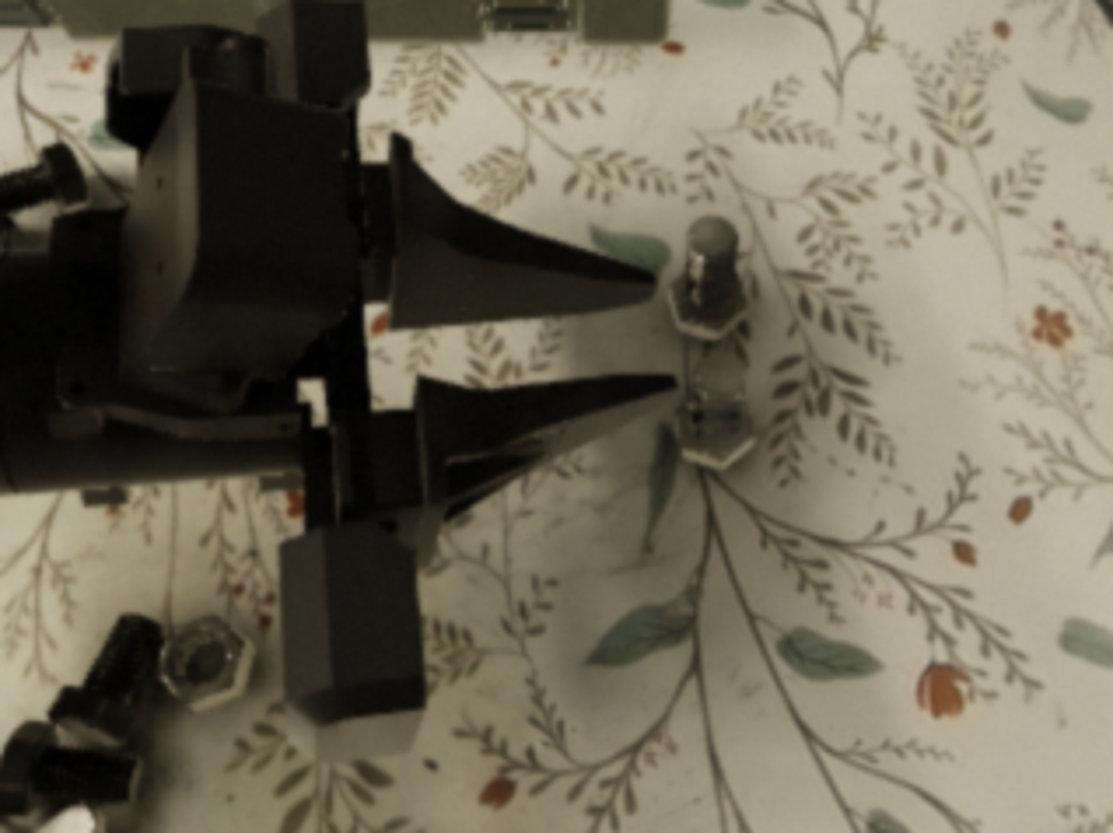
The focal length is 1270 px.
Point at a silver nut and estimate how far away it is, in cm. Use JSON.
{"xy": [166, 666], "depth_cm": 36.3}
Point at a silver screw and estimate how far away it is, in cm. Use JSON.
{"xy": [708, 278], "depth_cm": 39.5}
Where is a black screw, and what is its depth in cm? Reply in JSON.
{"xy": [117, 775], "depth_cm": 35.0}
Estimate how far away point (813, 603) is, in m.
0.386
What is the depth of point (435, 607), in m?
0.385
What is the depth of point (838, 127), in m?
0.463
